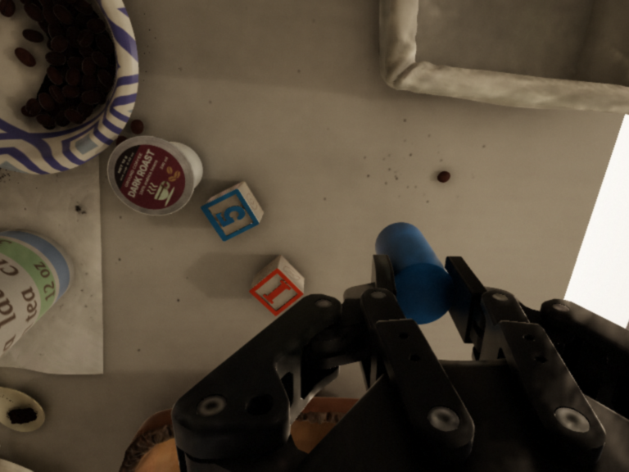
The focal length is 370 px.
Q1. How far does the TCP still need to travel forward to reach the level of the small block at (238, 210) in cm? Digits only.
A1. 9.9

Q2. how far ahead of the gripper tips is the spoon along its axis
Measure in cm. Digits only.
A2. 10.6

Q3. For alignment with the small block at (238, 210), how much vertical motion in the tool frame does the gripper need in cm?
A3. up: 0.6

Q4. In this wrist-cam shot, should you move up or down to point straight at the spoon?
A4. down

Q5. Is the small block at (238, 210) found on the right side of the jaws from the camera's view?
A5. no

Q6. In the wrist cam view, is the beans at (70, 37) up or down from where the gripper points, and by how much in cm?
A6. up: 11.5

Q7. Relative to the gripper, how far over to the left or right is the spoon in cm?
A7. left: 31.6

Q8. Specify the displacement of the fingertips to the coffee pod, resolved along the gripper's left-right, up-down and forward-back axes. Measure in cm.
A8. left: 16.0, up: 3.0 and forward: 7.8

